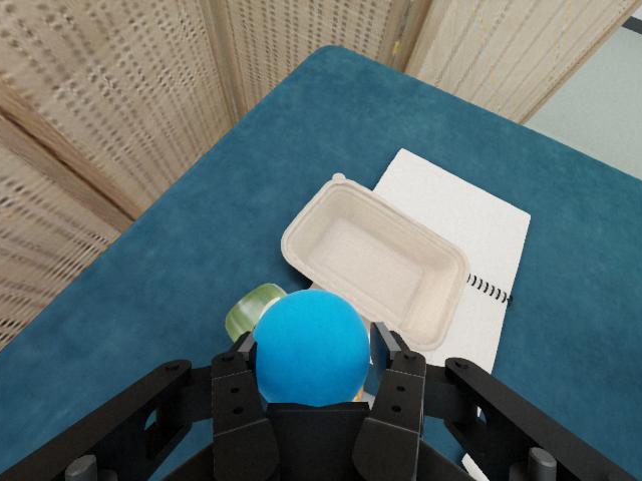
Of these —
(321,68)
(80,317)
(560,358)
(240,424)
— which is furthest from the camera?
(321,68)

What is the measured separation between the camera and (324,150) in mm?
384

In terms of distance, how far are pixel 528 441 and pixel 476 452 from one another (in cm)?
2.5

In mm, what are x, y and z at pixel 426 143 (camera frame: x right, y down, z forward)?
(175, -161, 411)

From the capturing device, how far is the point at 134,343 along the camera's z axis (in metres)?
0.258

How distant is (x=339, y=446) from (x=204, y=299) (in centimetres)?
25.4

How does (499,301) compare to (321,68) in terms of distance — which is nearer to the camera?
(499,301)

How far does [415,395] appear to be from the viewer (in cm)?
7.2

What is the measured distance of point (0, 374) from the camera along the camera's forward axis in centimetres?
23.9

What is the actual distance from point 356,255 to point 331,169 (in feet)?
0.456

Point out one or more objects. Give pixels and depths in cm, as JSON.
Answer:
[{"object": "blue ball", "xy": [291, 346], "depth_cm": 10.9}, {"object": "beige rectangular food container", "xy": [329, 248], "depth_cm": 30.9}]

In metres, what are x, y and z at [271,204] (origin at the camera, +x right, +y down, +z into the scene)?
(-0.064, -0.048, 0.336)

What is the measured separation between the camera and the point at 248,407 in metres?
0.068

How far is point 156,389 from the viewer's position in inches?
3.33

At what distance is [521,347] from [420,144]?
314 millimetres

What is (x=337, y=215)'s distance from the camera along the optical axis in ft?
1.061

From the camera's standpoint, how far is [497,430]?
7.3cm

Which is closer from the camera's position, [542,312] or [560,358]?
[560,358]
